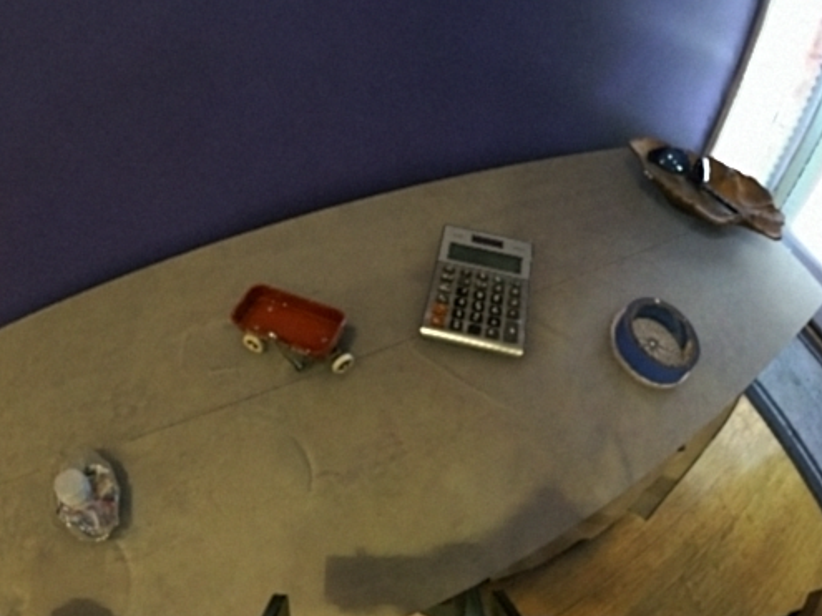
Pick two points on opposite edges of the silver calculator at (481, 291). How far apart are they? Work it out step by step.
Actual size ≈ 10.2 cm
Opposite edges: (432, 280), (529, 302)
Size in pixels = √((529 − 432)² + (302 − 280)²) = 99 px
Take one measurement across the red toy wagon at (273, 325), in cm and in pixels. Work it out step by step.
Actual size ≈ 10.3 cm
Opposite edges: (232, 312), (338, 347)
Size in pixels = √((338 − 232)² + (347 − 312)²) = 112 px
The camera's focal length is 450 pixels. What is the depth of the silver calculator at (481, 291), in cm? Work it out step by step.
Distance = focal length × actual size ÷ size in pixels = 450 × 10.2 ÷ 99 = 46.4 cm
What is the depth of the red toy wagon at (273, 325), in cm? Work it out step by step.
Distance = focal length × actual size ÷ size in pixels = 450 × 10.3 ÷ 112 = 41.4 cm
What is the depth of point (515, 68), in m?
0.508
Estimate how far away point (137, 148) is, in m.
0.386
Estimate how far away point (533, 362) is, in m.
0.404
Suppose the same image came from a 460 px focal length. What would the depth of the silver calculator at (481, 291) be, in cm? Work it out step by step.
Distance = focal length × actual size ÷ size in pixels = 460 × 10.2 ÷ 99 = 47.4 cm
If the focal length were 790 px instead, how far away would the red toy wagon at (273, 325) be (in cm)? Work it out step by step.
Distance = focal length × actual size ÷ size in pixels = 790 × 10.3 ÷ 112 = 72.7 cm
